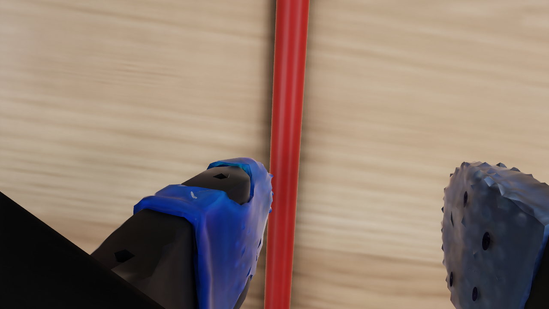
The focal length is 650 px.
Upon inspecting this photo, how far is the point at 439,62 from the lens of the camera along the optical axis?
16.9 cm

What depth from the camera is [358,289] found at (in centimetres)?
20.7

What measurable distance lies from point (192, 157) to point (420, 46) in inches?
2.75

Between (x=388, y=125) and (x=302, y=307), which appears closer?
(x=388, y=125)

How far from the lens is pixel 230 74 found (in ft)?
0.565

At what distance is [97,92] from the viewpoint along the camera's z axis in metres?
0.176

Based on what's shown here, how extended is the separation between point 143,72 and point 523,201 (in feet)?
0.366

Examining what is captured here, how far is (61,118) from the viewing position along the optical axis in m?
0.180

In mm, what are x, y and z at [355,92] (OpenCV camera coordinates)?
(22, -17, 174)

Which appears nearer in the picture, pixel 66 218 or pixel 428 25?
pixel 428 25

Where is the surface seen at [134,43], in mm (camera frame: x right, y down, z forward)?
(-36, -29, 169)

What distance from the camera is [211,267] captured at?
0.093 m

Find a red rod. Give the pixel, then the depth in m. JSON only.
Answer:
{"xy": [281, 127], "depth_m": 0.168}

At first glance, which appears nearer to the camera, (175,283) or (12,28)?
(175,283)

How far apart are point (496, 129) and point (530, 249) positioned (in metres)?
0.095

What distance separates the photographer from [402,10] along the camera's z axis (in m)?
0.163

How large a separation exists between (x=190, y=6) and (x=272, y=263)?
7.7 centimetres

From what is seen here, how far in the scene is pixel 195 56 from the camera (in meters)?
0.170
